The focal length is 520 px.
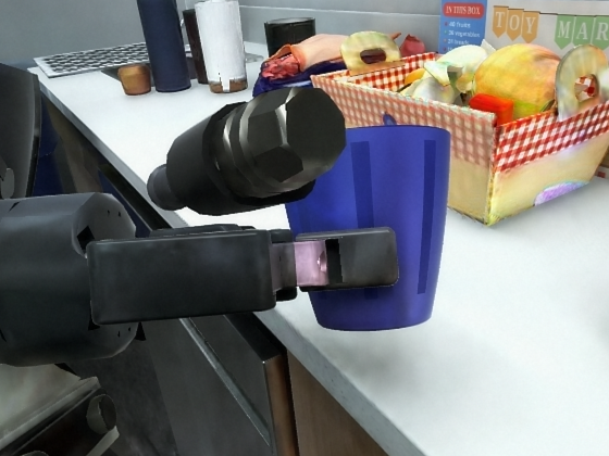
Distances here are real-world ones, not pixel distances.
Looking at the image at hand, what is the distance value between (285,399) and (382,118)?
0.881 ft

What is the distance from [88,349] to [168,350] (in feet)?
2.085

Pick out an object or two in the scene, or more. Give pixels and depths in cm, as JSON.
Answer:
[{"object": "dark blue bottle", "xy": [161, 37], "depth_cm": 98.9}, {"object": "white tumbler", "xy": [218, 61], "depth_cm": 96.0}, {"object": "flat chequered slab", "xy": [50, 68], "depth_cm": 142.1}]

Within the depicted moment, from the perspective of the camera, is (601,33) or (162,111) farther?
(162,111)

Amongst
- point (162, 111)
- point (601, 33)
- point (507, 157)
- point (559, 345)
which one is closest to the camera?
point (559, 345)

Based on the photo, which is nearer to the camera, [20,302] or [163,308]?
[163,308]

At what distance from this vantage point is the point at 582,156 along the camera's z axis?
0.459m

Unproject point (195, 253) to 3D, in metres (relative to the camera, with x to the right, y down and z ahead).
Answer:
(-0.035, 0.008, 0.166)

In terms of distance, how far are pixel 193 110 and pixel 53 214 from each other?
718mm

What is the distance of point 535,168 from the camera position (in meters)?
0.423

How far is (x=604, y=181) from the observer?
0.501 m

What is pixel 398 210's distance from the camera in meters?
0.198

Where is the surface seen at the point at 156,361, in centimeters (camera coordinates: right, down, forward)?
(-28.6, 25.7, 100.0)

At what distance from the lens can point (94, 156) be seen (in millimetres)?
1018

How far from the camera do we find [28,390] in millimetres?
234

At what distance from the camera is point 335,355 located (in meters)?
0.309

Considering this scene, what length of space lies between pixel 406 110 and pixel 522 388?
26.0 centimetres

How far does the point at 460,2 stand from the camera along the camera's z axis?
0.594 meters
